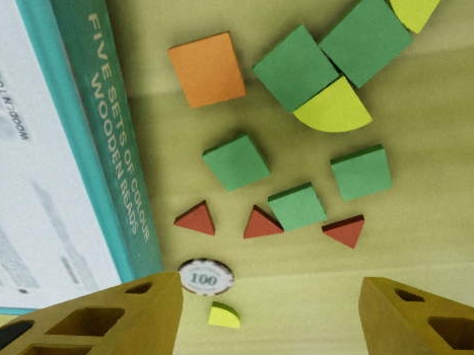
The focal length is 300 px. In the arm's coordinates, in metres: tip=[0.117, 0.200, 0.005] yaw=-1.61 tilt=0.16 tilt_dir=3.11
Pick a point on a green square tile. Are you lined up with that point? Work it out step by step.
Green square tile: pixel (371, 47)
Where the gripper would land: (266, 150)
Offset right in the picture ~ 0.039 m
Offset up in the picture ~ 0.050 m
Picture right, in the arm's axes = (cos(yaw), sin(yaw)) = (cos(-1.61), sin(-1.61)) = (-0.039, -0.999)
Picture up, in the arm's axes = (-sin(yaw), cos(yaw)) = (0.999, -0.039)
Move = offset right * picture right + offset up * picture up = 0.039 * (-0.039, -0.999) + 0.050 * (0.999, -0.039) = (0.048, -0.041) m
Target = tip + move = (0.117, 0.200) + (0.048, -0.041) = (0.165, 0.159) m
Length of the move = sqrt(0.048**2 + (-0.041)**2) = 0.063 m
Lined up (within 0.02 m)? 0.063 >= 0.02, so no
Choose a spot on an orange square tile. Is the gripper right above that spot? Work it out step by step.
Orange square tile: pixel (219, 65)
Where the gripper would land: (266, 150)
Offset right in the picture ~ -0.020 m
Offset up in the picture ~ 0.043 m
Picture right, in the arm's axes = (cos(yaw), sin(yaw)) = (cos(-1.61), sin(-1.61)) = (-0.039, -0.999)
Picture up, in the arm's axes = (-sin(yaw), cos(yaw)) = (0.999, -0.039)
Move = offset right * picture right + offset up * picture up = -0.020 * (-0.039, -0.999) + 0.043 * (0.999, -0.039) = (0.044, 0.018) m
Target = tip + move = (0.117, 0.200) + (0.044, 0.018) = (0.161, 0.218) m
Length of the move = sqrt(0.044**2 + 0.018**2) = 0.048 m
Lined up (within 0.02 m)? 0.048 >= 0.02, so no
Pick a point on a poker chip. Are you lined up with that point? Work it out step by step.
Poker chip: pixel (192, 279)
Where the gripper would land: (266, 150)
Offset right in the picture ~ -0.050 m
Offset up in the picture ~ -0.102 m
Picture right, in the arm's axes = (cos(yaw), sin(yaw)) = (cos(-1.61), sin(-1.61)) = (-0.039, -0.999)
Picture up, in the arm's axes = (-sin(yaw), cos(yaw)) = (0.999, -0.039)
Move = offset right * picture right + offset up * picture up = -0.050 * (-0.039, -0.999) + (-0.102) * (0.999, -0.039) = (-0.100, 0.054) m
Target = tip + move = (0.117, 0.200) + (-0.100, 0.054) = (0.017, 0.254) m
Length of the move = sqrt((-0.100)**2 + 0.054**2) = 0.114 m
Lined up (within 0.02 m)? 0.114 >= 0.02, so no
